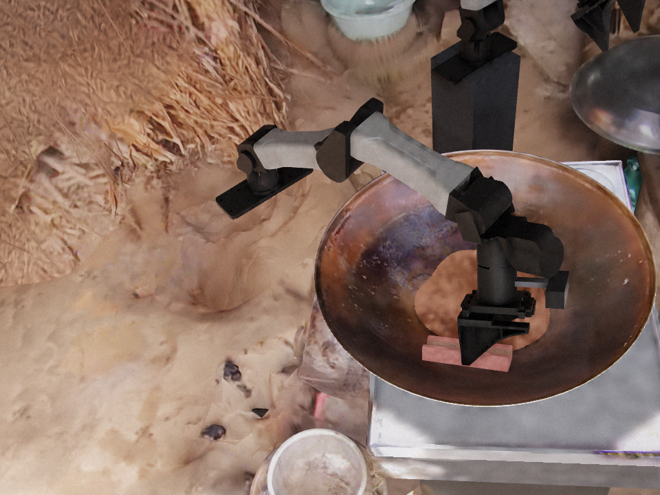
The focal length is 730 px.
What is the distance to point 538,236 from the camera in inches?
38.53

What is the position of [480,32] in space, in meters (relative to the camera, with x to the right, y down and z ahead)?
(0.315, -0.448, 1.535)

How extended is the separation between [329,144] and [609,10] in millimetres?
522

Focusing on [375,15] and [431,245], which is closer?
[431,245]

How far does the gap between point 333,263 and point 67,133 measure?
1.448m

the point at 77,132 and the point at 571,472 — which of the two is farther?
the point at 77,132

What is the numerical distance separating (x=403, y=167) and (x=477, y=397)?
34.6 cm

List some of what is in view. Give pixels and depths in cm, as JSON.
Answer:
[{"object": "pink grey block", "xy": [501, 363], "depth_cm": 109.2}]

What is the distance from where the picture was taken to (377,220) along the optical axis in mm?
1322

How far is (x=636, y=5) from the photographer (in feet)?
4.156

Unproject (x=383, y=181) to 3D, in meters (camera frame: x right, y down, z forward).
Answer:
(0.096, -0.120, 1.330)

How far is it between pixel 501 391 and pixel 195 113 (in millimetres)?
1618

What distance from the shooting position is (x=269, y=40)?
8.518ft

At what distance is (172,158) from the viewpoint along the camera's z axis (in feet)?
7.942

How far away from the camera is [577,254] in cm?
124.7

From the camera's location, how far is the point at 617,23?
2472 millimetres

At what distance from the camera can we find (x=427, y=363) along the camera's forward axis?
117.7cm

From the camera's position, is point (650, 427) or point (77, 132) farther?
point (77, 132)
